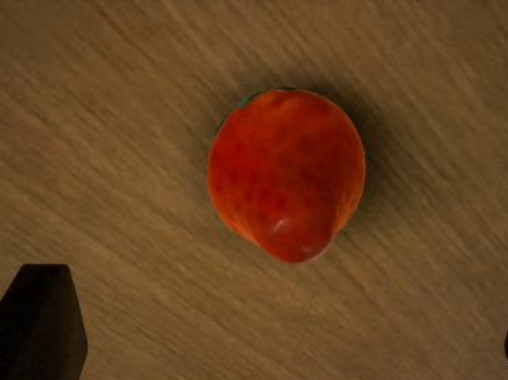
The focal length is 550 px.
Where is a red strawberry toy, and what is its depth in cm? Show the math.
Position in the image: (301, 146)
Edges: (239, 234), (334, 101)
Size in pixels = √((334 - 239)² + (234 - 101)²) = 163 px
Physical size ≈ 4.2 cm
Depth = focal length · physical size / size in pixels = 550 · 4.2 / 163 = 14.2 cm
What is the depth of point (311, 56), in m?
0.152
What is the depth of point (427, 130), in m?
0.164
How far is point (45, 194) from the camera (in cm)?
17.5
